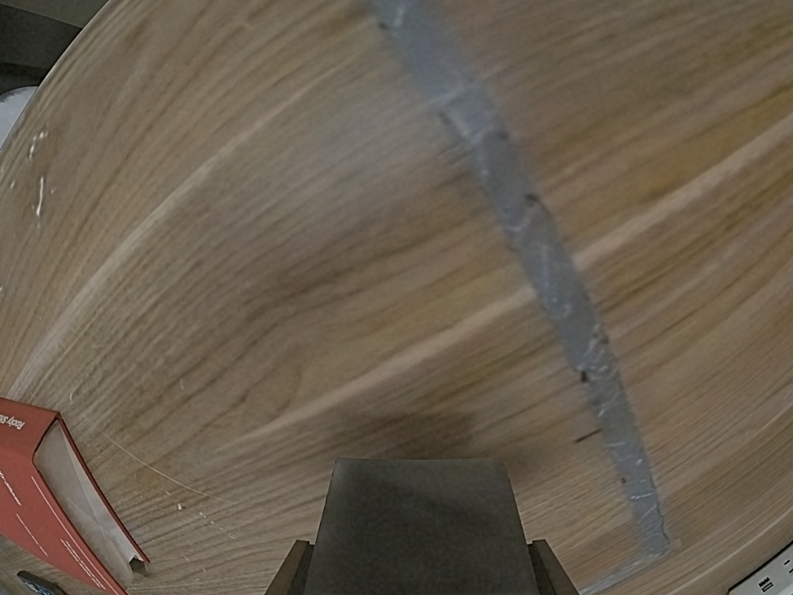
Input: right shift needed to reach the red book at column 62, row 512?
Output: No.
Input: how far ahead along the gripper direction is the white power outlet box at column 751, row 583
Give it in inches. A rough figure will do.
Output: Roughly 5 inches.
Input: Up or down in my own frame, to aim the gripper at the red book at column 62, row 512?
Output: Down.
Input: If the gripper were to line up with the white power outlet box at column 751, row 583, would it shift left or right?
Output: Right.
